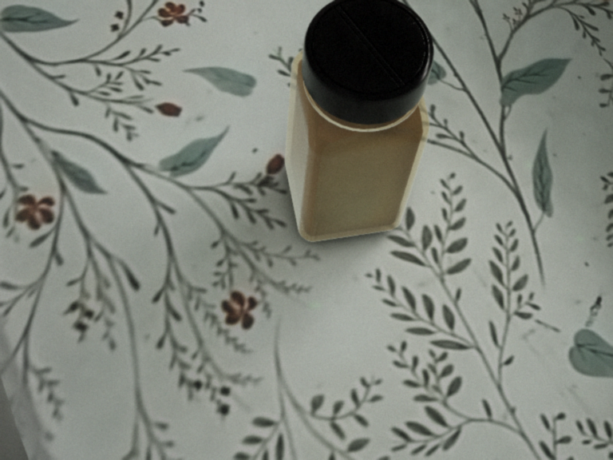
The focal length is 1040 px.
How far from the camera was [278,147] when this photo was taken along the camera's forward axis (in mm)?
440

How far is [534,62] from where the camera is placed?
465mm

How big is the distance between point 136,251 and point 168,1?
123mm

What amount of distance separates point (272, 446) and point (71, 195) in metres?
0.132

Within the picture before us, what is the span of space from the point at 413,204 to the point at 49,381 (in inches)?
6.37

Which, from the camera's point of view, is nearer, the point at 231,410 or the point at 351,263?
the point at 231,410

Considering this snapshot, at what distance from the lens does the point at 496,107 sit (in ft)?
1.490

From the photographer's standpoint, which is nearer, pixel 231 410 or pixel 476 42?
pixel 231 410

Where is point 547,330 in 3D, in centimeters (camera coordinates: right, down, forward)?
(9.6, 4.0, 41.2)

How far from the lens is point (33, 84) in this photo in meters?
0.447

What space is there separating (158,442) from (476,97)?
0.659 feet

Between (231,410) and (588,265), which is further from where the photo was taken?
(588,265)

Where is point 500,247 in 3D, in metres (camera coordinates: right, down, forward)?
(0.080, 0.007, 0.426)

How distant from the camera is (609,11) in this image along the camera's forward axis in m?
0.479

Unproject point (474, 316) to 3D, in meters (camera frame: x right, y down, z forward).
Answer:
(0.067, 0.034, 0.413)

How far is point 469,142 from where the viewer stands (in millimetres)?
446

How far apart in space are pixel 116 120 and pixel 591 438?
0.758ft

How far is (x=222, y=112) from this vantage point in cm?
44.6

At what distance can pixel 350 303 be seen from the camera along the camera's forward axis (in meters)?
0.412

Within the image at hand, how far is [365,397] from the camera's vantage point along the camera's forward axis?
397mm

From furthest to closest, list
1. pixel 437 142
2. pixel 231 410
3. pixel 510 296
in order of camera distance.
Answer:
1. pixel 437 142
2. pixel 510 296
3. pixel 231 410

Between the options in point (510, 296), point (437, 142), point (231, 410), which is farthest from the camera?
point (437, 142)

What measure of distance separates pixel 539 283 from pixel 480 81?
0.319 feet
